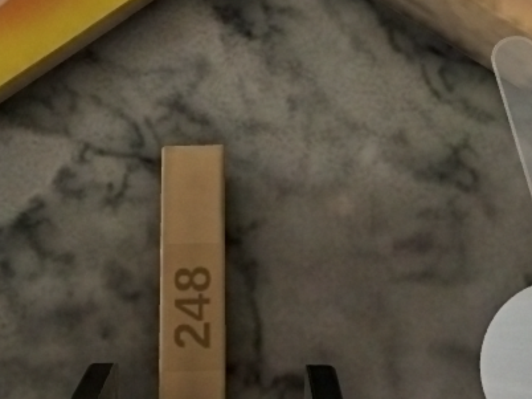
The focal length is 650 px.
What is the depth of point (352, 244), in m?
0.17
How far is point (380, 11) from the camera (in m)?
0.18
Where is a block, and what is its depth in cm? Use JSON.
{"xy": [201, 369], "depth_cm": 14.4}
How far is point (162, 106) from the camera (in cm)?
17.8
